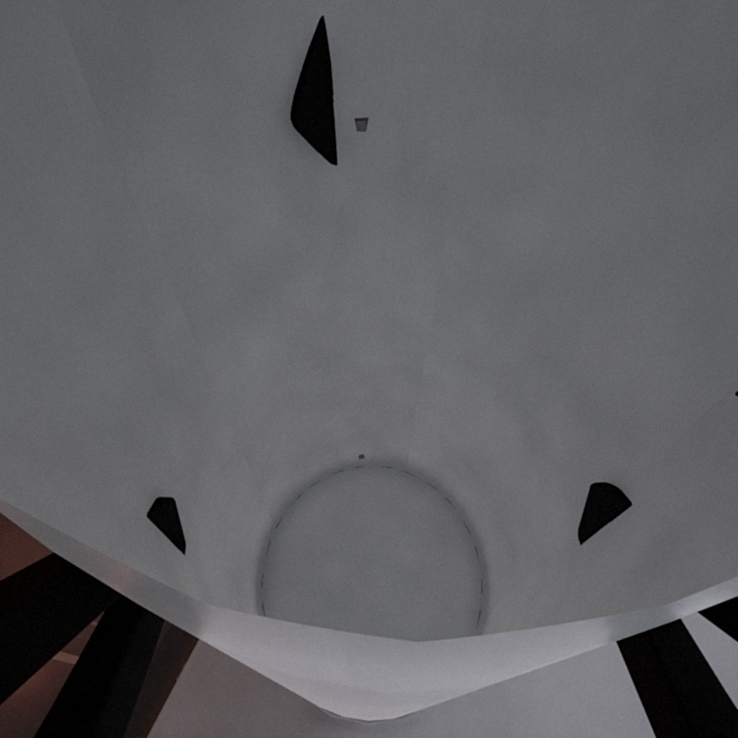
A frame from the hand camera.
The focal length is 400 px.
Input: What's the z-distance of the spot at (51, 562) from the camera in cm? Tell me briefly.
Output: Estimated at 5.2 centimeters.
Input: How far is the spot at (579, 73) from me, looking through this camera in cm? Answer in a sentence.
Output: I'd estimate 6.6 centimeters.
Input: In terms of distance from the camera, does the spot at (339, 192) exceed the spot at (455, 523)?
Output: No.
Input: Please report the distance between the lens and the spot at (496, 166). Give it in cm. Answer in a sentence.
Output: Its depth is about 8.4 centimeters.
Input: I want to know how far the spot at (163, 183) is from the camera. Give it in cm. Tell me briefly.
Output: Maybe 7.0 centimeters.
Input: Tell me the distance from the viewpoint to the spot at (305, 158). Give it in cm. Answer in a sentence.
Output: It's 8.6 centimeters away.
